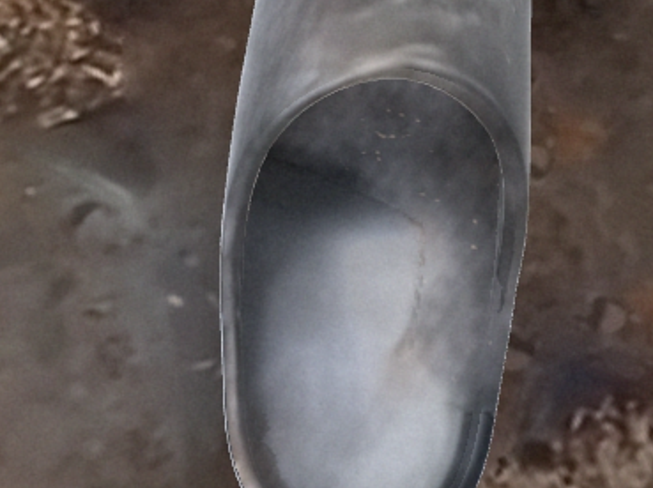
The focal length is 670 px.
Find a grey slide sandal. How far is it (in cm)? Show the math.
Pixel: (363, 379)
Opposite edges: (224, 199), (527, 230)
Apparent size = sqrt((527 - 224)**2 + (230 - 199)**2) = 305 px
Real size ~ 10.2 cm
Depth = focal length * real size / apparent size = 670 * 10.2 / 305 = 22.4 cm
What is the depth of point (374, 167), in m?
0.256
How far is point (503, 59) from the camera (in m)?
0.210
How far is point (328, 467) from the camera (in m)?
0.228
